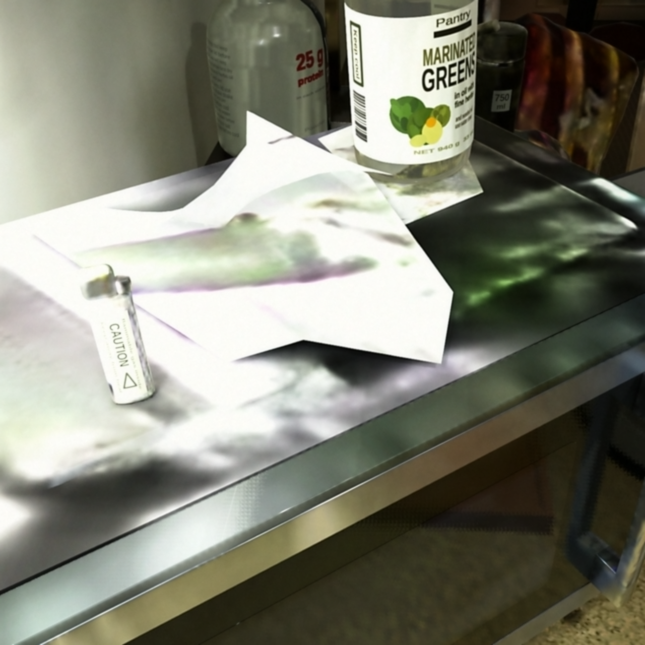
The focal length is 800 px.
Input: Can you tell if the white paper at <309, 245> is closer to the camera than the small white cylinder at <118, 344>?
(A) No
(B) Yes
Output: A
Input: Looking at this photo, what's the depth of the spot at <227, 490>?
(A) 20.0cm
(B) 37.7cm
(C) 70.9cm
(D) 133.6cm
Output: B
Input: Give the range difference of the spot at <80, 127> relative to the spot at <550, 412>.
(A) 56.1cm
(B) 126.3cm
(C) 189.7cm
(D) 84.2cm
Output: A
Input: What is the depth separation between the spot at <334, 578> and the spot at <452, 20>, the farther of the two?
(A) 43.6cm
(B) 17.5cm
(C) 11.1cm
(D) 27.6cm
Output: C
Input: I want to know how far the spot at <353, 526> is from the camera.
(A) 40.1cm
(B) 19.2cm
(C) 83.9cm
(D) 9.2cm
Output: A
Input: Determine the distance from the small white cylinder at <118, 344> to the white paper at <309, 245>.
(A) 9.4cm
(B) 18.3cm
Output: B
